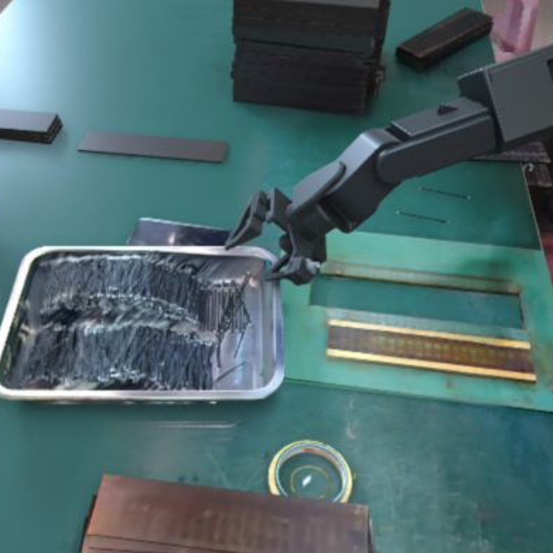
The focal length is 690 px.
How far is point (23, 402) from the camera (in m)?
0.884
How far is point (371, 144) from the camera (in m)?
0.833
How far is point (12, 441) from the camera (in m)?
0.843
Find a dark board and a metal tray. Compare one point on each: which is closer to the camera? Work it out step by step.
Dark board: at (108, 143), depth ≈ 128.5 cm
Metal tray: at (225, 268), depth ≈ 102.5 cm
Depths: 102.5 < 128.5
Closer: metal tray
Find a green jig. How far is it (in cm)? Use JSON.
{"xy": [369, 345], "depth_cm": 93.3}
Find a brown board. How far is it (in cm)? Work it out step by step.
Pixel: (126, 519)
Edge pixels: (94, 505), (367, 537)
Apparent span = √((367 - 94)² + (537 - 505)²) = 275 px
True span ≈ 27.0 cm
Distance from the camera = focal length × true span / apparent span = 690 × 27.0 / 275 = 67.7 cm
